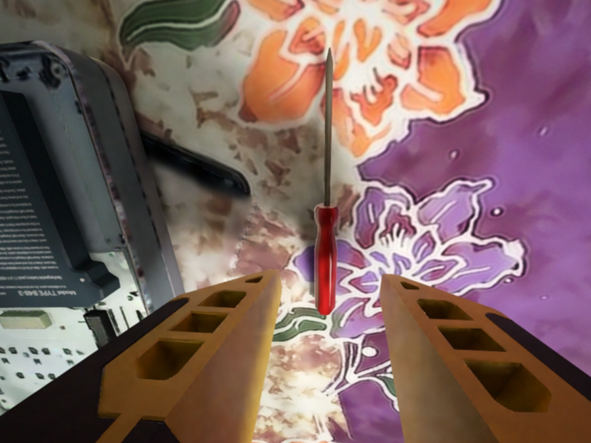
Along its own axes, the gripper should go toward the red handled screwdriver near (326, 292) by 0.1cm left and 1.5cm down.
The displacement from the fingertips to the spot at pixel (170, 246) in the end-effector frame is 8.2cm left, 0.1cm up and 1.7cm forward.
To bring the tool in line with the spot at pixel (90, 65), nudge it left.
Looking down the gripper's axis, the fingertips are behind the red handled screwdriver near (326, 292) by 0.7cm.
